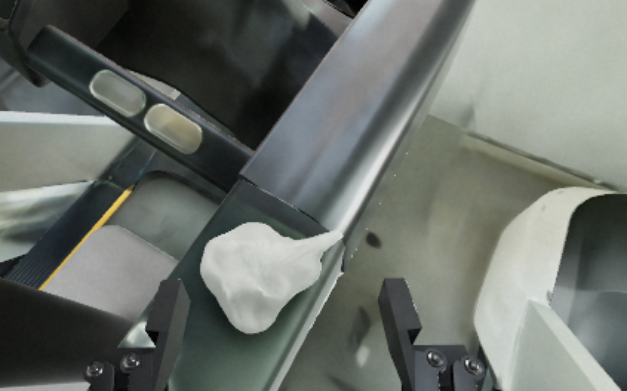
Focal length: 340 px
the point at (x=196, y=52) distance from lens	34 cm
depth to the crumpled white wipe at (x=246, y=288)	15 cm
est. distance the black treadmill crossbar at (x=97, y=71) to the crumpled white wipe at (x=246, y=288)	24 cm
camera distance difference the point at (x=168, y=261) vs the point at (x=261, y=22)	47 cm
the black treadmill crossbar at (x=97, y=71) distance from lens	27 cm
the point at (x=129, y=99) distance from viewpoint	26 cm
distance from camera to the point at (x=154, y=354)	10 cm
